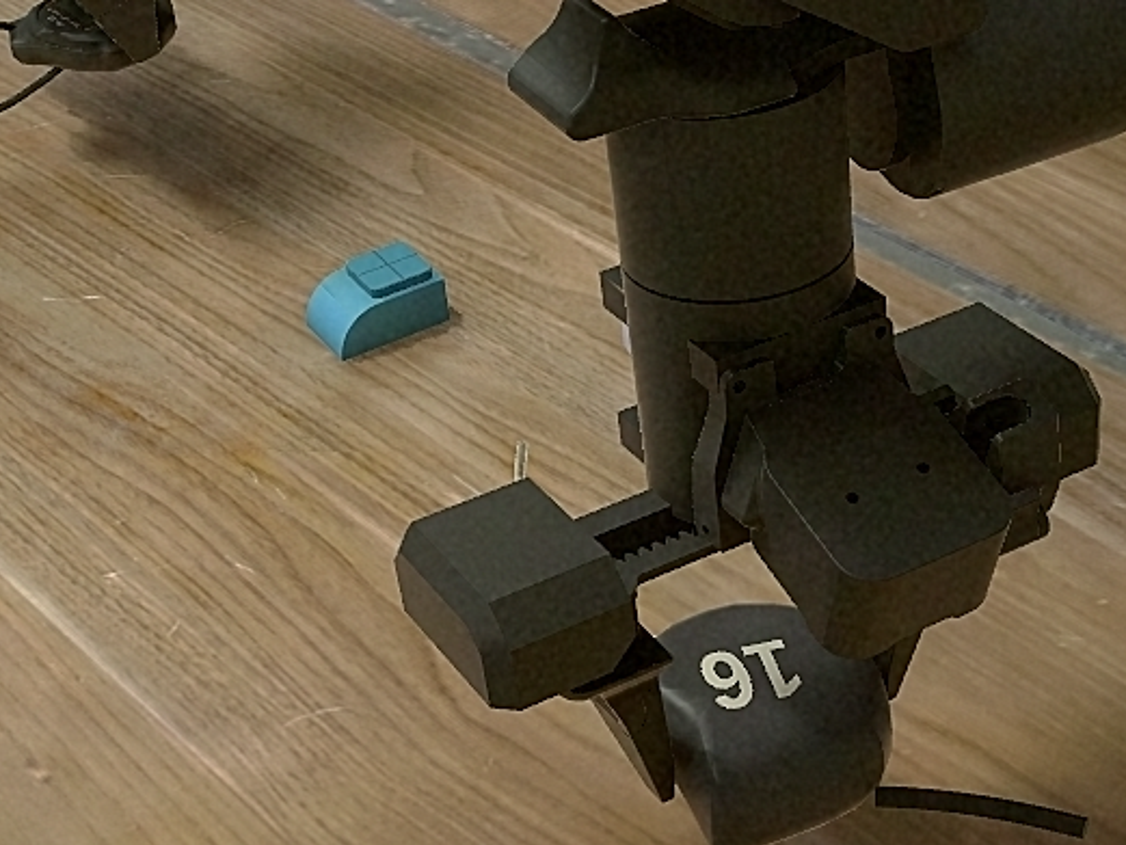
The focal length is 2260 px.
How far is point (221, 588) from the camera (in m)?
0.776
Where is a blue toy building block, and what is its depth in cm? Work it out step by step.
Pixel: (390, 303)
Edge pixels: (307, 325), (439, 274)
Size in pixels = √((439 − 307)² + (325 − 274)²) = 142 px
Physical size ≈ 5.7 cm
Depth = focal length × physical size ÷ size in pixels = 2260 × 5.7 ÷ 142 = 90.7 cm
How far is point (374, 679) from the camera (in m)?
0.737
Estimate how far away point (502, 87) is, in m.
1.033
